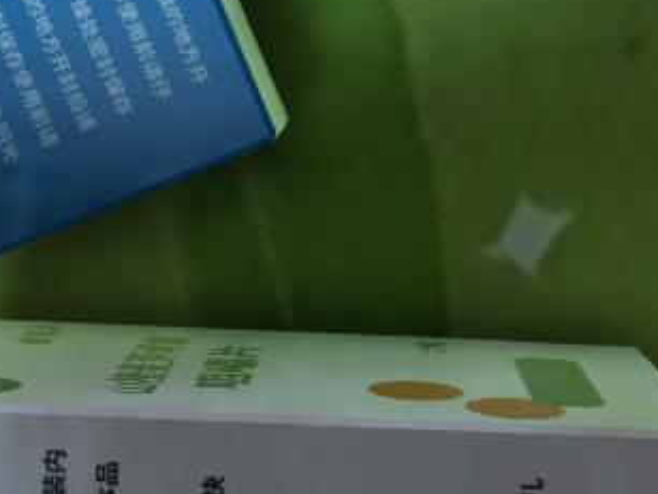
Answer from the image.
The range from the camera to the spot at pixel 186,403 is 5.1 inches.
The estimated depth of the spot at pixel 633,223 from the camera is 6.4 inches.
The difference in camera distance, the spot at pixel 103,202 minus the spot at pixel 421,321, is -1.0 inches.
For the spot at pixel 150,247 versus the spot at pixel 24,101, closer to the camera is the spot at pixel 24,101.
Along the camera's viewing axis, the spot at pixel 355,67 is 6.4 inches out.
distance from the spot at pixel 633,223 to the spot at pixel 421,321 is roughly 0.9 inches
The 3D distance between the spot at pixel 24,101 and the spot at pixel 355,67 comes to 1.5 inches.
